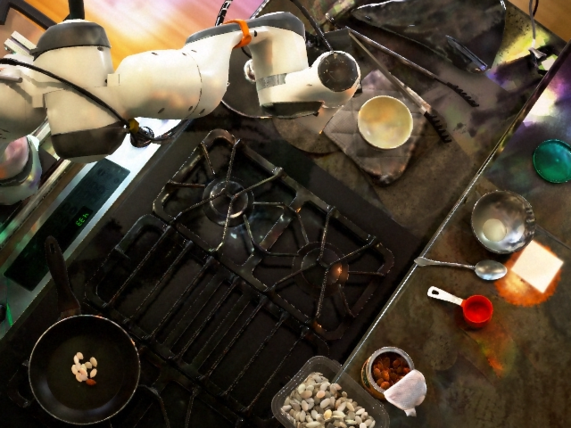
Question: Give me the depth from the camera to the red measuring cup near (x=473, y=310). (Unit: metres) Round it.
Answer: 2.2 m

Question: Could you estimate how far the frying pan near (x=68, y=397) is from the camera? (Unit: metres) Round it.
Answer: 2.2 m

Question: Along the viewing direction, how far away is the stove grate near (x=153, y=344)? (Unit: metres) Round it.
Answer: 2.2 m

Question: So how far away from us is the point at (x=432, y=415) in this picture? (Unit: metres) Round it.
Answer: 2.1 m

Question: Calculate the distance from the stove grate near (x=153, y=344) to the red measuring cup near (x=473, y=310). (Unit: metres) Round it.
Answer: 0.6 m

